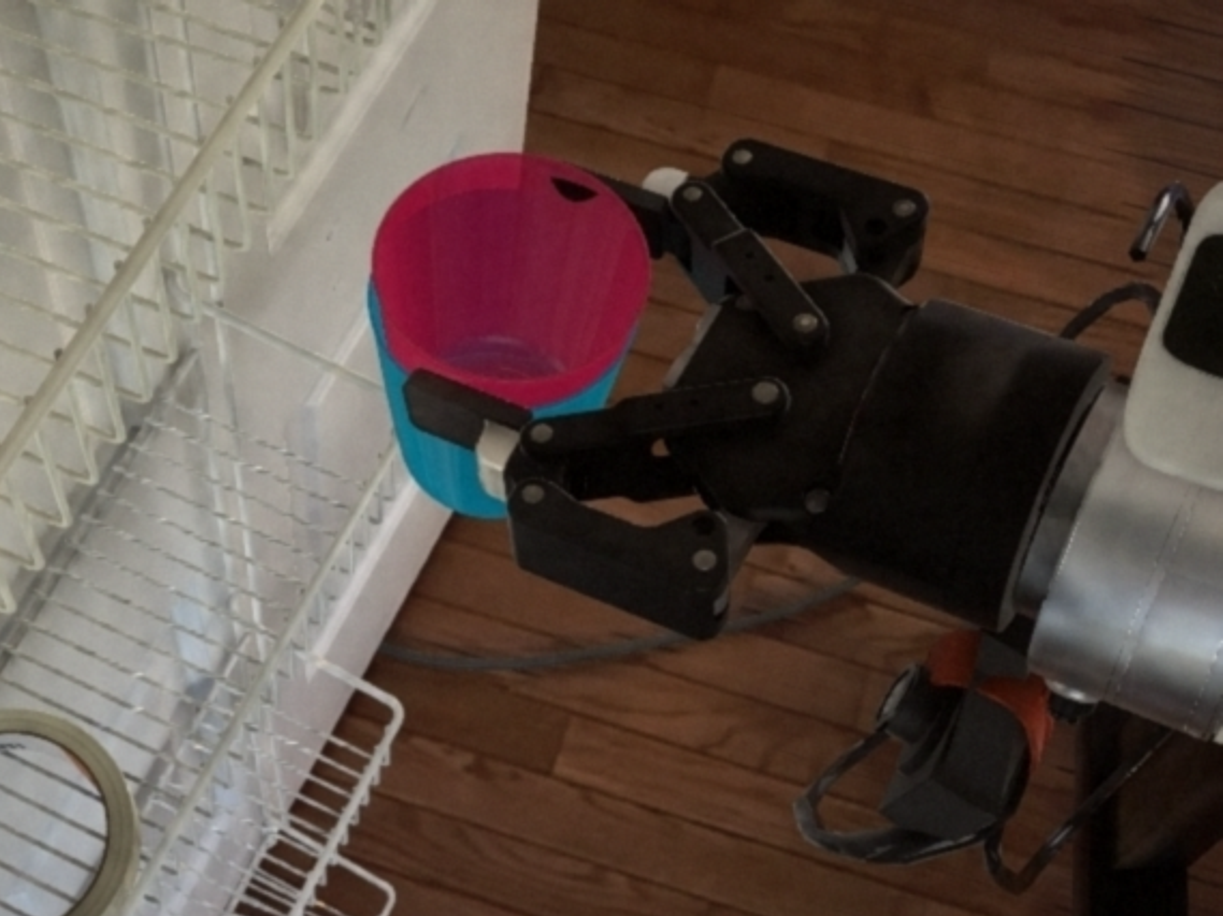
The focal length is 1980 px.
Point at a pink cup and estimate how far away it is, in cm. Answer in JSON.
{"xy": [482, 310], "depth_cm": 61.6}
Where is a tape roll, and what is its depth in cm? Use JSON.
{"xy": [119, 800], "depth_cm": 75.0}
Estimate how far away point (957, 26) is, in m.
1.936
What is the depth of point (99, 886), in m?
0.736
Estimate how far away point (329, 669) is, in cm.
108.1
